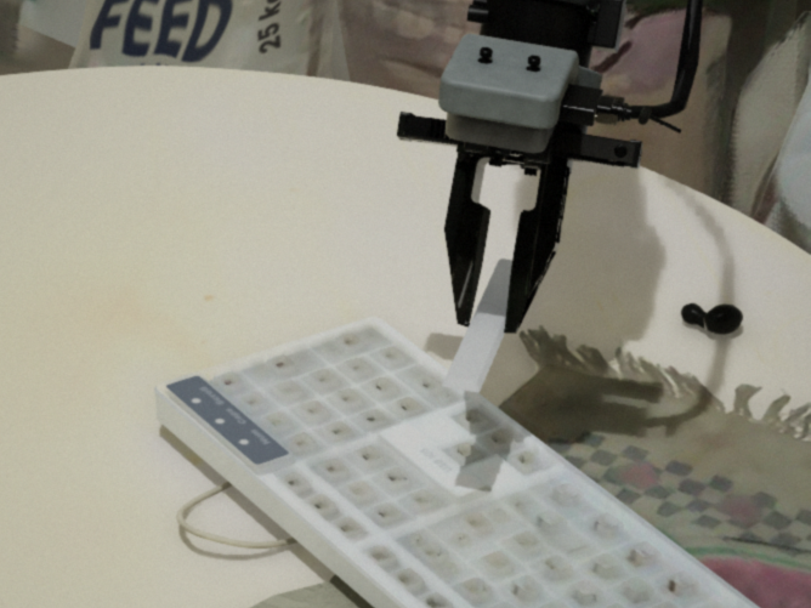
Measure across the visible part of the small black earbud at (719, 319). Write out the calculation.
True size ≈ 2.9 cm
Edges: (683, 319), (742, 319)
Size in pixels = 742 - 683 = 59 px
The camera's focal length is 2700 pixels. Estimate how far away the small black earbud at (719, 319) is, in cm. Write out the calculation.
Depth = focal length · true size / size in pixels = 2700 · 2.9 / 59 = 132.7 cm
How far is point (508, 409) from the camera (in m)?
1.25
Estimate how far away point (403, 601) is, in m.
1.10
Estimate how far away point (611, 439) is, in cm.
123.1
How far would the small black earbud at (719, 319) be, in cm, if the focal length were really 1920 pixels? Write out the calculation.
Depth = focal length · true size / size in pixels = 1920 · 2.9 / 59 = 94.4 cm
